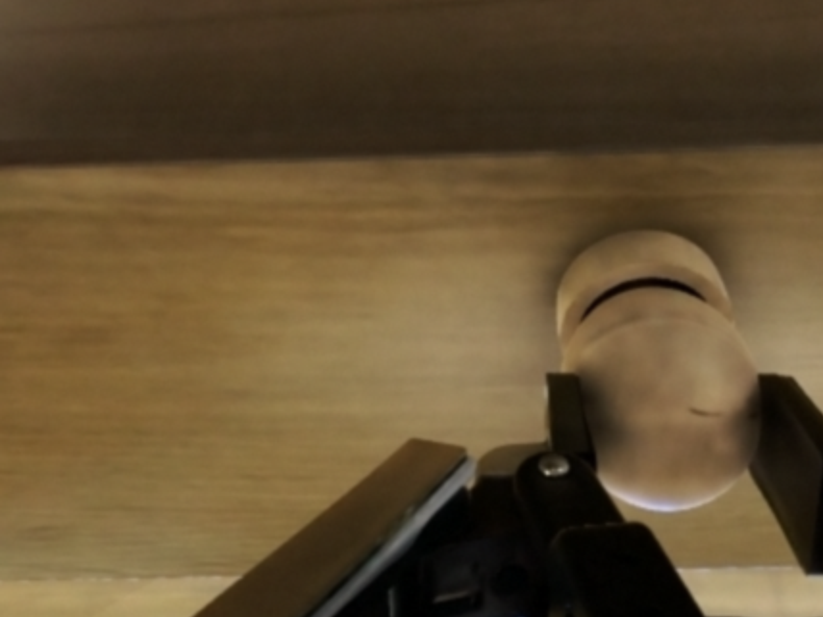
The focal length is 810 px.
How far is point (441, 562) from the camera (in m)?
0.110
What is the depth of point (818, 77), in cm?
30.7
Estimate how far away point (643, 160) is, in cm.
18.3
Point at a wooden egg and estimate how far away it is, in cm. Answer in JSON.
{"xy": [652, 402], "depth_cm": 14.8}
